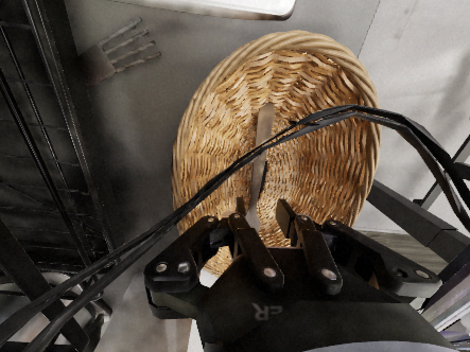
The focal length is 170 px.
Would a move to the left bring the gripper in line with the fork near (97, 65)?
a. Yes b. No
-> a
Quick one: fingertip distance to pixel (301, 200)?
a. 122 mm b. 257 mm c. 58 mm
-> c
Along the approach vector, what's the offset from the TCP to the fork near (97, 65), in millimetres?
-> 17 mm
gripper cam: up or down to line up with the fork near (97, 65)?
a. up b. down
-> a
